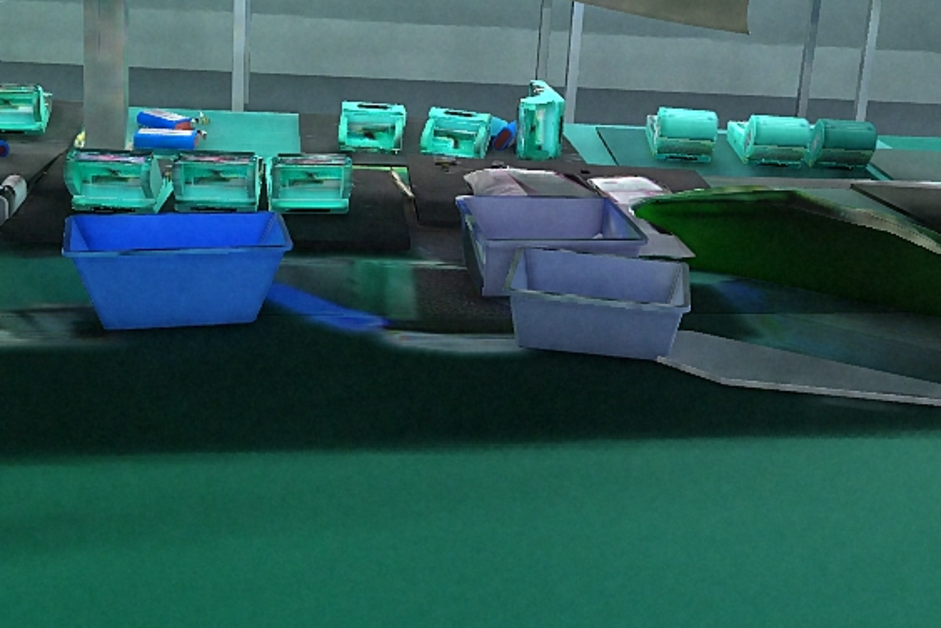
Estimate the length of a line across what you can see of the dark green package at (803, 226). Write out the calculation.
Real size ≈ 9.2 cm
Endpoints: (791, 287), (810, 193)
Size in pixels = sqrt((810 - 791)^2 + (287 - 193)^2) = 96 px
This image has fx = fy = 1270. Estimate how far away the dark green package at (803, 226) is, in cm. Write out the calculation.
Depth = focal length * real size / size in pixels = 1270 * 9.2 / 96 = 121.7 cm
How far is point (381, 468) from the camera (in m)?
0.810
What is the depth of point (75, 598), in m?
0.651
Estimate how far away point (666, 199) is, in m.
1.253
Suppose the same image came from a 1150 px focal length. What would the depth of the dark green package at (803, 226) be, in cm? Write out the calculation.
Depth = focal length * real size / size in pixels = 1150 * 9.2 / 96 = 110.2 cm
